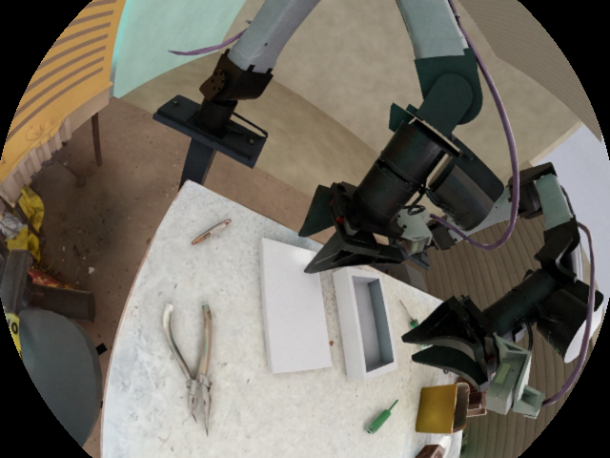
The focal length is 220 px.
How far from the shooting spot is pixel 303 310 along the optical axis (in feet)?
0.92

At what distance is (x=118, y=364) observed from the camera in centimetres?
12.8

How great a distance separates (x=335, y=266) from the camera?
260mm

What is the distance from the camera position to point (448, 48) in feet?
0.35

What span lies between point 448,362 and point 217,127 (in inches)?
19.87

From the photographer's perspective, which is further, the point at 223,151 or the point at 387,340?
the point at 223,151

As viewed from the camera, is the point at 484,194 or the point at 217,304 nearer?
the point at 484,194

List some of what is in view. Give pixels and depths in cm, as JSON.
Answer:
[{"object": "pliers", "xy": [207, 388], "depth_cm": 16.1}, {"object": "white box", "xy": [371, 341], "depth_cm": 33.0}]

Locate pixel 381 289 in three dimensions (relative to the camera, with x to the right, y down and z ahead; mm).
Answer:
(140, 110, 365)

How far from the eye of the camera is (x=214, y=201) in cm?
29.2

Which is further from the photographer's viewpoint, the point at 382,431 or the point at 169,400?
the point at 382,431

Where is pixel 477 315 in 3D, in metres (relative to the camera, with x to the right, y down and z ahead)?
(0.190, 0.095, 0.169)

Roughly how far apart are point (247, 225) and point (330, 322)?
0.638 feet

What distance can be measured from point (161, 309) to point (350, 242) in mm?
214

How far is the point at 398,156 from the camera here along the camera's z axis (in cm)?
18.7

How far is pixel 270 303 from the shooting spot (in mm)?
258

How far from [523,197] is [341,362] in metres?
0.48

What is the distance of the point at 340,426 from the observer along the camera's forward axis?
0.729ft
